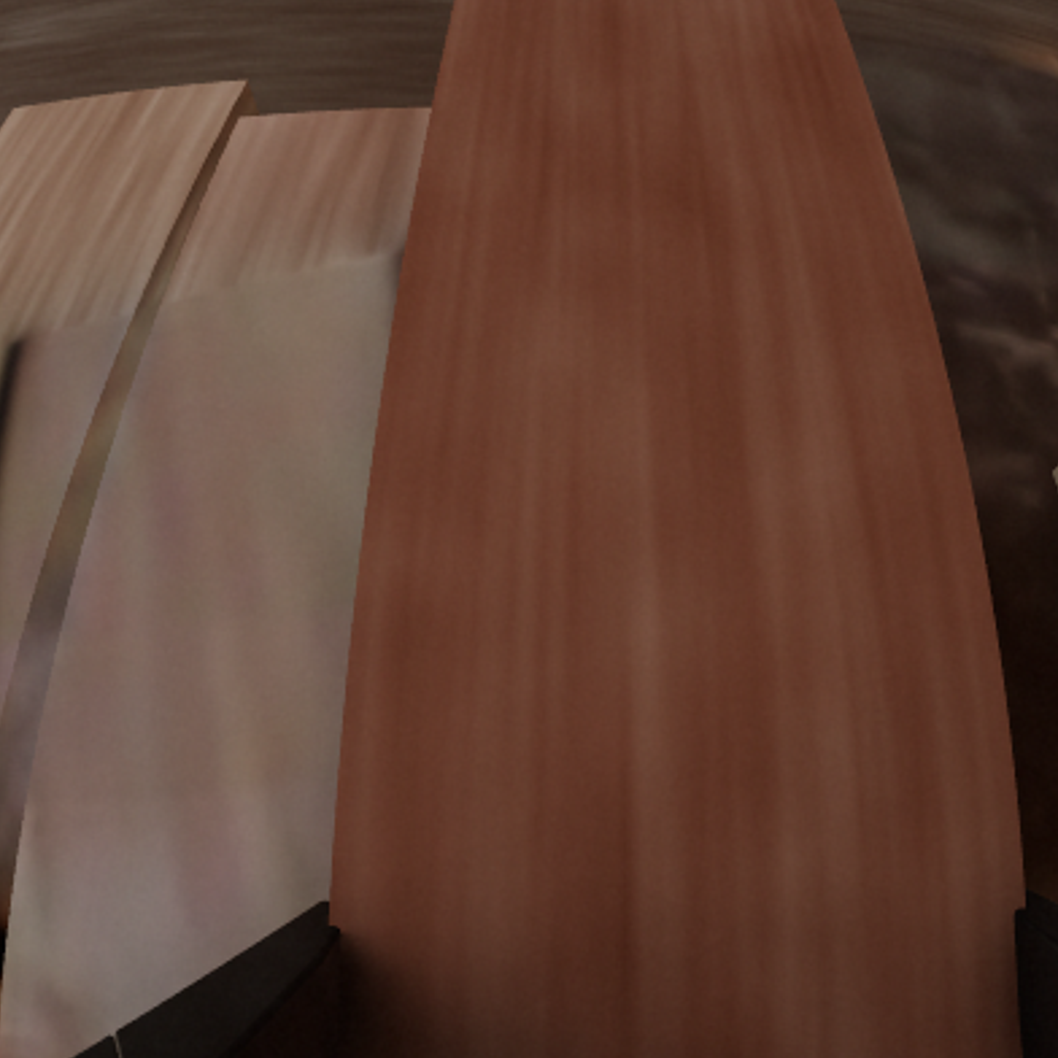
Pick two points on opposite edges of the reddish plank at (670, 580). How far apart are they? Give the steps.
Real size ≈ 7.2 cm
Opposite edges: (356, 580), (987, 580)
Size in the image = 987 - 356 = 631 px
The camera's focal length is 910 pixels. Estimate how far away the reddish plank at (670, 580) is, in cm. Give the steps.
Distance = focal length · real size / size in the image = 910 · 7.2 / 631 = 10.4 cm
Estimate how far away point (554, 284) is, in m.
0.12
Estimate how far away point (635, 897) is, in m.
0.09
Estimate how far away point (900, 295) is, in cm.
11.5
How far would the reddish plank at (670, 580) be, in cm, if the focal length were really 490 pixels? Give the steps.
Distance = focal length · real size / size in the image = 490 · 7.2 / 631 = 5.6 cm
